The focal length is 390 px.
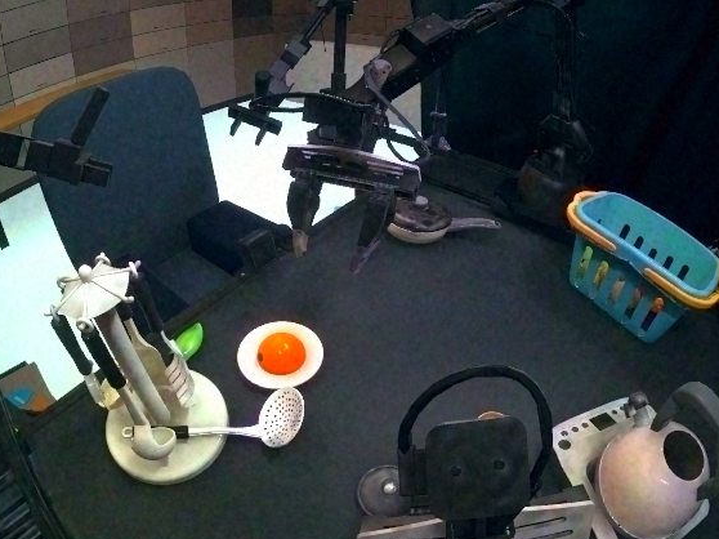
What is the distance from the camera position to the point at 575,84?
537 millimetres

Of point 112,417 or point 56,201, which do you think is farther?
point 56,201

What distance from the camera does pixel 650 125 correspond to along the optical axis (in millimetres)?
616

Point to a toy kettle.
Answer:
(634, 486)

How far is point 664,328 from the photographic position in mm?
426

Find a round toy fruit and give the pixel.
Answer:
(272, 350)

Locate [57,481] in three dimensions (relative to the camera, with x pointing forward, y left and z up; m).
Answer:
(0.279, 0.313, -0.224)

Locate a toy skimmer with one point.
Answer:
(273, 411)

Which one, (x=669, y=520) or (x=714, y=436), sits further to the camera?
(x=714, y=436)

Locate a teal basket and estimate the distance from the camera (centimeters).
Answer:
[697, 277], 45.4 centimeters

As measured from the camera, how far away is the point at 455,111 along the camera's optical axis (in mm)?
882

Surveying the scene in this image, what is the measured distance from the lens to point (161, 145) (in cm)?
83.3

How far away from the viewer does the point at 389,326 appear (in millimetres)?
490

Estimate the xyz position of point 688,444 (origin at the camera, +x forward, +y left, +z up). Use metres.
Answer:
(0.271, -0.336, -0.182)

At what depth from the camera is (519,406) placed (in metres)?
0.398

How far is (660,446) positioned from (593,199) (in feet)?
1.310

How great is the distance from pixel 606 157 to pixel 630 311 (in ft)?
1.369

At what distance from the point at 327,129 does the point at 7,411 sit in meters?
0.850

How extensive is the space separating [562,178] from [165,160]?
0.884 meters

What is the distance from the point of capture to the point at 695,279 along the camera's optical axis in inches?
18.08

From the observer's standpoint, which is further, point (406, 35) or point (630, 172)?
point (630, 172)
